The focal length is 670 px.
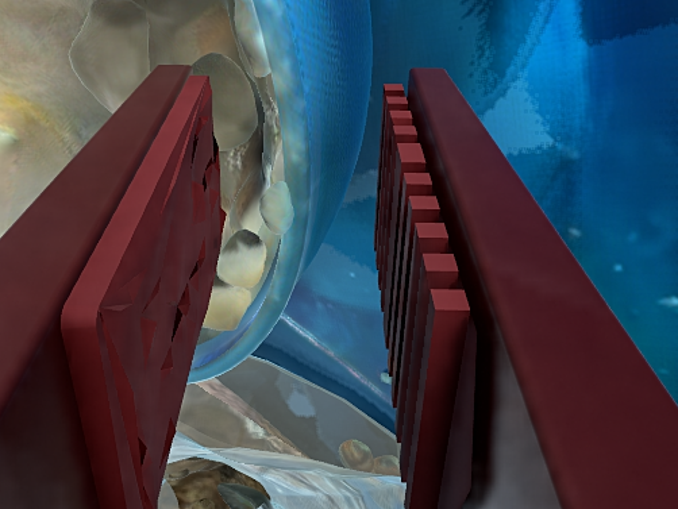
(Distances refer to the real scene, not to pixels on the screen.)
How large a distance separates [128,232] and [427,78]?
0.04 metres

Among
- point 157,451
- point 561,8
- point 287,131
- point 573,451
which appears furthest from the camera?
point 561,8

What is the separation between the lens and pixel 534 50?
106 mm

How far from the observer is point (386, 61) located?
0.12m

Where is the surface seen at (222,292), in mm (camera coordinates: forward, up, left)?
(99, -6, 17)

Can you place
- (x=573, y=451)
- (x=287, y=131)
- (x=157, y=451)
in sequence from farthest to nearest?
(x=287, y=131), (x=157, y=451), (x=573, y=451)

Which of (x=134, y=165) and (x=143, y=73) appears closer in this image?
(x=134, y=165)

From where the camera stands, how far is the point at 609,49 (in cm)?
10.0

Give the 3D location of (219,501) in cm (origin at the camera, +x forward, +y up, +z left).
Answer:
(24.4, -9.1, 4.4)

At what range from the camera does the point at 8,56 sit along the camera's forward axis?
0.12m

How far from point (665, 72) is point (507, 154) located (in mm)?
28

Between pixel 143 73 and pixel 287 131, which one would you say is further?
pixel 143 73

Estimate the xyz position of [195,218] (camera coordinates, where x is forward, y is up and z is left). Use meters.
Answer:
(0.063, 0.003, 0.014)

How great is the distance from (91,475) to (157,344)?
0.01 meters

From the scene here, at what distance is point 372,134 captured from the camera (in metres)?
0.13

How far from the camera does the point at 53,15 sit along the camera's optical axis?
12.6 centimetres

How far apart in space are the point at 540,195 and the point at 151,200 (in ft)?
0.28

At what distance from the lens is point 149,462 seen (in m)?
0.05

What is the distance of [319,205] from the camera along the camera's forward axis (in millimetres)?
88

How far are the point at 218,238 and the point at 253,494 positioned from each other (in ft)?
0.50

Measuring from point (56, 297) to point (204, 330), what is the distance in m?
0.08

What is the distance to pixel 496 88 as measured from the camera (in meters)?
0.11
